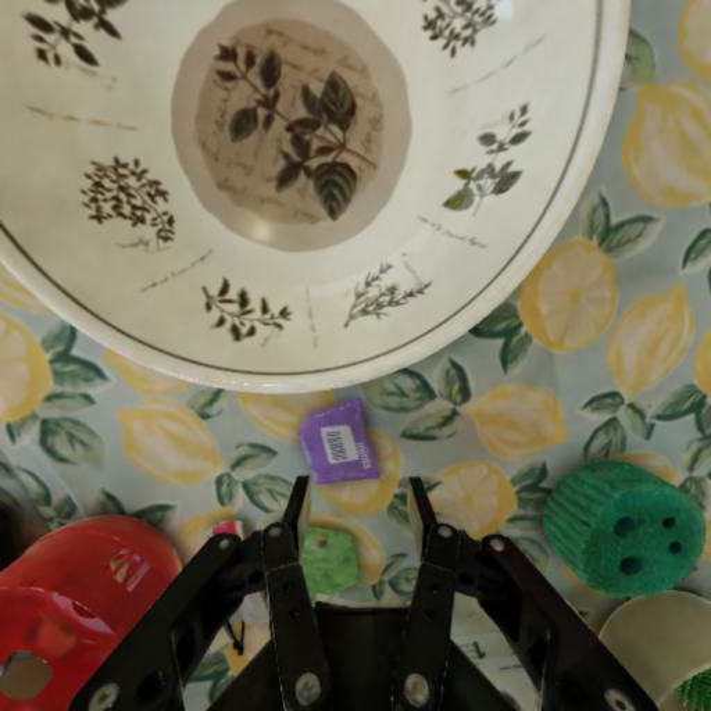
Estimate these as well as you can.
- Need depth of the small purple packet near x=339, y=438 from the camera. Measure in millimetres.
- 238 millimetres
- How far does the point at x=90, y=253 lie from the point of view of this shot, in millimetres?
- 176 millimetres
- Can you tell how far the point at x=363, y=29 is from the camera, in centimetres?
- 19.0 centimetres
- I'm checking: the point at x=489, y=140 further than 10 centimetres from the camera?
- Yes
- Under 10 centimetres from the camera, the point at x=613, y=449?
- No
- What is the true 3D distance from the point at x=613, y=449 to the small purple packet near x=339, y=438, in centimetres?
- 22.4 centimetres
